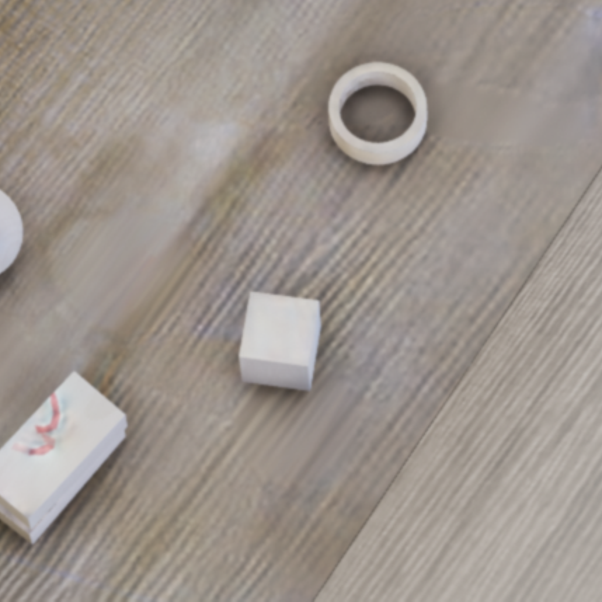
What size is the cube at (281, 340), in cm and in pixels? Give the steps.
Physical span ≈ 3.2 cm
Edges: (242, 335), (316, 346)
Span in the image = sqrt((316 - 242)^2 + (346 - 335)^2) = 75 px
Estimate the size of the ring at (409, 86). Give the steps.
Physical span ≈ 4.4 cm
Edges: (377, 62), (377, 163)
Span in the image = 163 - 62 = 101 px
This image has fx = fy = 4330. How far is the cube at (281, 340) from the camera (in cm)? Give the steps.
Depth = focal length * physical span / span in the image = 4330 * 3.2 / 75 = 184.7 cm
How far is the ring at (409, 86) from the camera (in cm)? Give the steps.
Depth = focal length * physical span / span in the image = 4330 * 4.4 / 101 = 188.6 cm
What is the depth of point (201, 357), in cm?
181.1
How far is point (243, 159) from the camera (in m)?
1.841
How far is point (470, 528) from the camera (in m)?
1.635
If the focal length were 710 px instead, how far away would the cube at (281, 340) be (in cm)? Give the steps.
Depth = focal length * physical span / span in the image = 710 * 3.2 / 75 = 30.3 cm
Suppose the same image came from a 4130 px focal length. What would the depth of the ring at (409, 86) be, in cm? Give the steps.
Depth = focal length * physical span / span in the image = 4130 * 4.4 / 101 = 179.9 cm
